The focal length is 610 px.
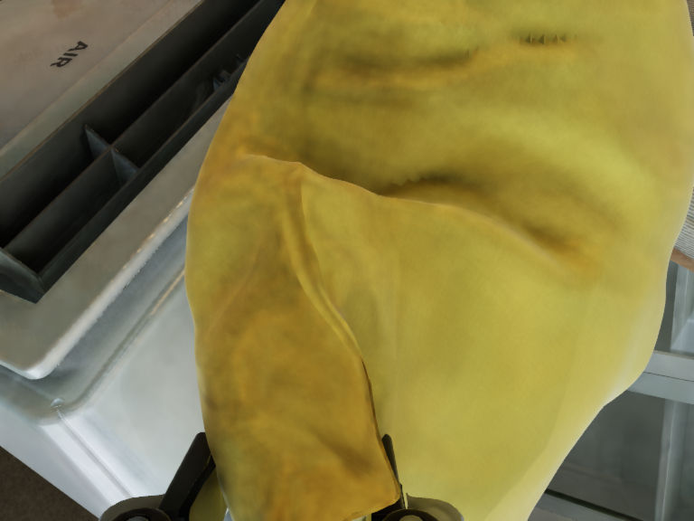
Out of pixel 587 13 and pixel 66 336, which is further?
pixel 66 336

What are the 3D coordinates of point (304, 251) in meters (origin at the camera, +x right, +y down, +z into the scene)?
(-0.010, -0.002, 0.139)

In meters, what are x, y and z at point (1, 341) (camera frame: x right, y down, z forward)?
(-0.155, 0.036, 0.275)

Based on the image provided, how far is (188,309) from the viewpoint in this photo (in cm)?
30.3

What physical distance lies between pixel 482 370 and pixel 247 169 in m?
0.101

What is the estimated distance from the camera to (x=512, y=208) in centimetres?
23.9

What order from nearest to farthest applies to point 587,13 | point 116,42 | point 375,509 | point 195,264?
1. point 375,509
2. point 195,264
3. point 587,13
4. point 116,42

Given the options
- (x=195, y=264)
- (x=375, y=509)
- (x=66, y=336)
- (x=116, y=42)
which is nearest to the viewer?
(x=375, y=509)

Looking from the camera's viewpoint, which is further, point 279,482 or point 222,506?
point 222,506

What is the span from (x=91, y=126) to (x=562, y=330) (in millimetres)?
273

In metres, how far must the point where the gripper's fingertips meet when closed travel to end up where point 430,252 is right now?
0.072

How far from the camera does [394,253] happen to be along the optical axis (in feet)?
0.566

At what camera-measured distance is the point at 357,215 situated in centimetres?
16.8

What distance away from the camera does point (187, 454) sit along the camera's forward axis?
143 millimetres

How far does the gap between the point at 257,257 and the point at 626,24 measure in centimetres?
17.2

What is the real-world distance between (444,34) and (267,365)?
0.119 meters

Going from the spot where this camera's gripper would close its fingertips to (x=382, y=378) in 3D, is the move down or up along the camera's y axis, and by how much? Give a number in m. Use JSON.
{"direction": "up", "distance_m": 0.023}

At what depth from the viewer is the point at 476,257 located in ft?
0.638

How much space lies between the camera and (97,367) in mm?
277

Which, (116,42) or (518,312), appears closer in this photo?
(518,312)

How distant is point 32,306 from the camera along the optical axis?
0.286 metres

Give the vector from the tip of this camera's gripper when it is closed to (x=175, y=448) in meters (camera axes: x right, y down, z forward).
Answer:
(-0.069, 0.038, 0.136)

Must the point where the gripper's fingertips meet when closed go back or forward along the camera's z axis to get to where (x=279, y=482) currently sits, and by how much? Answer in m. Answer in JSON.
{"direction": "back", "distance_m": 0.049}

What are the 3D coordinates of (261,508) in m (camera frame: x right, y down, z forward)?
(-0.016, 0.046, 0.113)

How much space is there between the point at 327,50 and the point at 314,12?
13mm

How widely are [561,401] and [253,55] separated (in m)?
0.183

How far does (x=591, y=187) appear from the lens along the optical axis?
0.786 ft
